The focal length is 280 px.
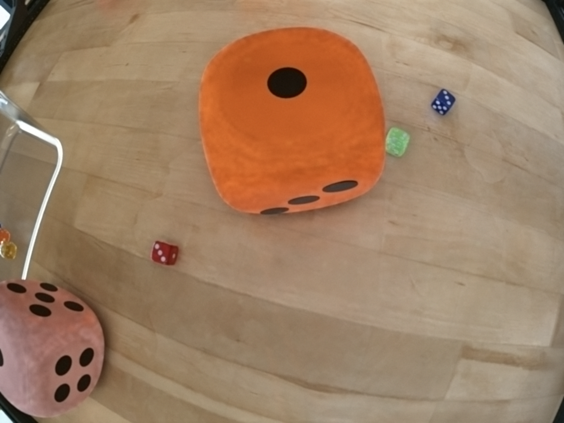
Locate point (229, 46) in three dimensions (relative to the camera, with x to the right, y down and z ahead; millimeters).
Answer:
(-25, -78, 115)

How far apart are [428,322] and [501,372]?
0.296 ft

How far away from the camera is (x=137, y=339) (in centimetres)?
17.0

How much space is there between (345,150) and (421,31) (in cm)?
20.3

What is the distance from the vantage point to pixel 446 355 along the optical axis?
0.498 feet

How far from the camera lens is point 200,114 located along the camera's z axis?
110 mm

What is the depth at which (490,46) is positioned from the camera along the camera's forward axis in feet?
0.629

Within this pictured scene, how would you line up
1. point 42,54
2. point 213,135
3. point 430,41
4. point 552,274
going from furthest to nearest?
point 42,54 > point 430,41 > point 552,274 > point 213,135

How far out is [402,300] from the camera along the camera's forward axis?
0.162 m

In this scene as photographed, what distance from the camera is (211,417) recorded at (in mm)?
157

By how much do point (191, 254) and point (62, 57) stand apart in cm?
31.3

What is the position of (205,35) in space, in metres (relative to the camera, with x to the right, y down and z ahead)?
(-0.070, -0.160, 0.213)

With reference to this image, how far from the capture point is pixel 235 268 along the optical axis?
0.573ft

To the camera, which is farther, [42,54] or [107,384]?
[42,54]

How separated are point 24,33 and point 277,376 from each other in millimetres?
635

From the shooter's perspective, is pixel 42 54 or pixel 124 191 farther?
pixel 42 54

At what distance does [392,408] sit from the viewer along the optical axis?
14.8cm
